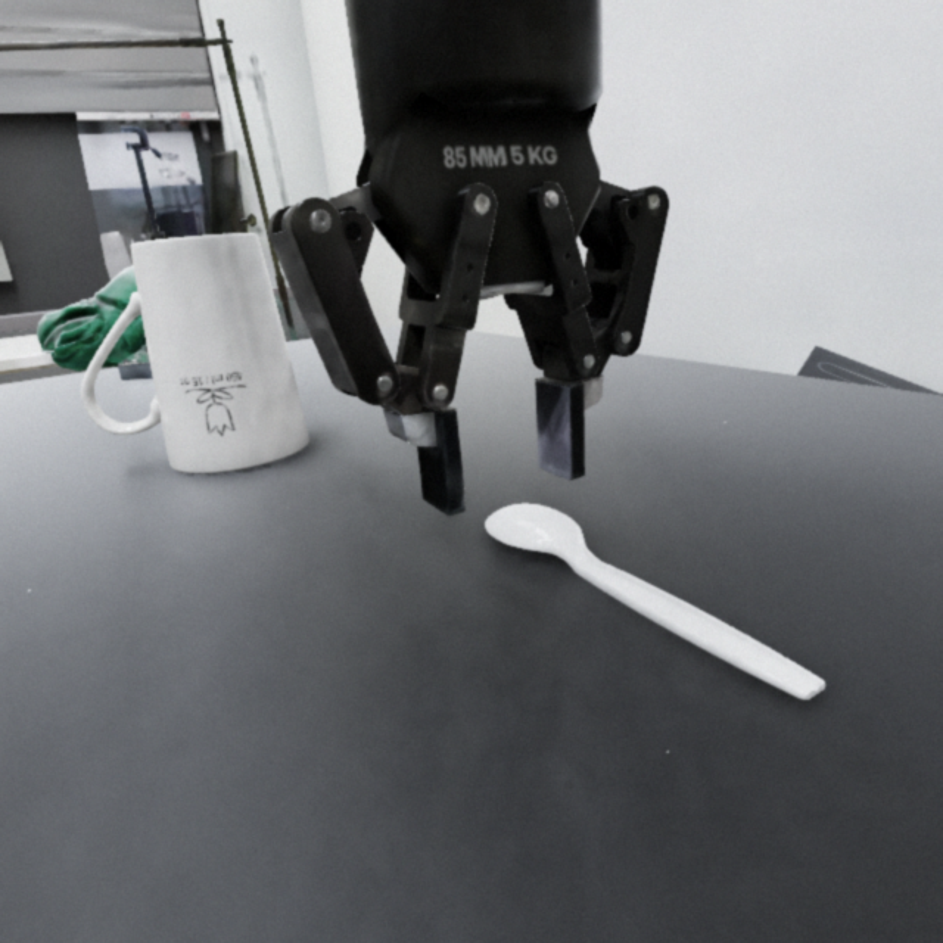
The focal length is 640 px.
> Would you mind estimating how wide the white mug is?
Options: 78 mm | 174 mm | 117 mm | 52 mm
117 mm
> How far off is the white spoon from whoever took this picture?
Options: 359 mm | 191 mm
191 mm
> Tell me how far it is between the white mug located at (190, 349) and the white spoon located at (679, 619).
Options: 172 mm | 485 mm | 289 mm
289 mm
